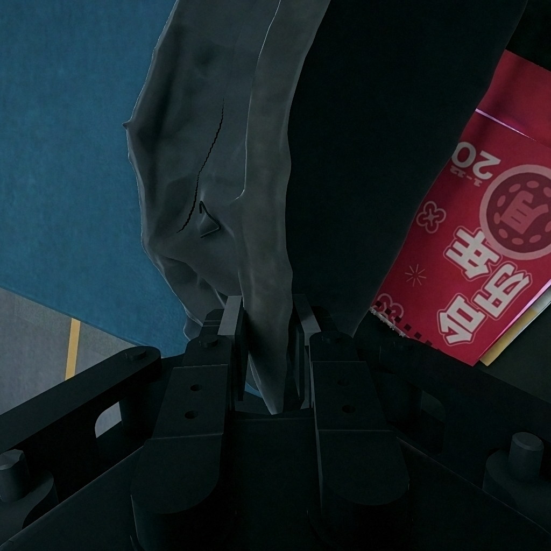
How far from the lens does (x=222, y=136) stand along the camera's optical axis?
0.36 m

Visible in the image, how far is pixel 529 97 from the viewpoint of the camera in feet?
0.78

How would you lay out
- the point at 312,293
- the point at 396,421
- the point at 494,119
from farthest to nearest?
the point at 494,119
the point at 312,293
the point at 396,421

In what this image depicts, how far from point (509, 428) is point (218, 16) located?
360mm

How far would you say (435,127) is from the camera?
0.18 m

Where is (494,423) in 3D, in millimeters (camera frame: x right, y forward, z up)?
(43, 85, -29)

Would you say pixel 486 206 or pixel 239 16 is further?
pixel 239 16

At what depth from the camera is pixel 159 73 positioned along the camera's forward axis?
1.185 feet

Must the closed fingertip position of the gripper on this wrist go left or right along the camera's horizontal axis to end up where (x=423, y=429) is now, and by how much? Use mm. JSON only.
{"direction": "right", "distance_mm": 40}

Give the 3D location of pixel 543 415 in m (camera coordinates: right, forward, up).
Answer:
(0.052, 0.083, -0.027)

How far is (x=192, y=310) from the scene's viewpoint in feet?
1.22

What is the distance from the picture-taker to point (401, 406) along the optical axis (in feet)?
0.36

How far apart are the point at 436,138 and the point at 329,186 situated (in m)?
0.07

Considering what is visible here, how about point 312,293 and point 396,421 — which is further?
point 312,293

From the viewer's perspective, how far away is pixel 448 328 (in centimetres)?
27.7

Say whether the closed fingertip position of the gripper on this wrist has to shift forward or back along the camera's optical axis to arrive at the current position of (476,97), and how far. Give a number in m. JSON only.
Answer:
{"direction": "forward", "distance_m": 0.040}

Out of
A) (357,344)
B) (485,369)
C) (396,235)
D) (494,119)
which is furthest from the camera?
(357,344)

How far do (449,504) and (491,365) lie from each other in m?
0.26

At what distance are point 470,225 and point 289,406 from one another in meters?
0.15

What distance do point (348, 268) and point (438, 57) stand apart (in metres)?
0.09

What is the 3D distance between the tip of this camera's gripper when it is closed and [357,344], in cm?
18.8

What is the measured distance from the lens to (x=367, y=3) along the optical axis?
4.94 inches

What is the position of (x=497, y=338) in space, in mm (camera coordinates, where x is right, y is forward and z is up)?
(139, 268, -40)

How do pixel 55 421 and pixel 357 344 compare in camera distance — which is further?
pixel 357 344

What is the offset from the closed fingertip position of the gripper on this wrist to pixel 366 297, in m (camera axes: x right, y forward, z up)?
(0.049, 0.063, 0.008)

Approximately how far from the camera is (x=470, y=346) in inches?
10.66

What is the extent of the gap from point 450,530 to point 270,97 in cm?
9.9
